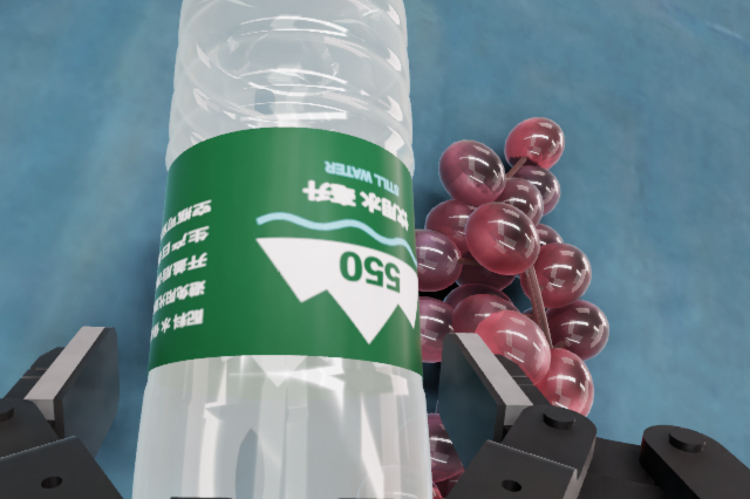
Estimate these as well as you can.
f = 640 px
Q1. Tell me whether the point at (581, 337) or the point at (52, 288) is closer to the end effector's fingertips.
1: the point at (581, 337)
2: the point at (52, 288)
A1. 2

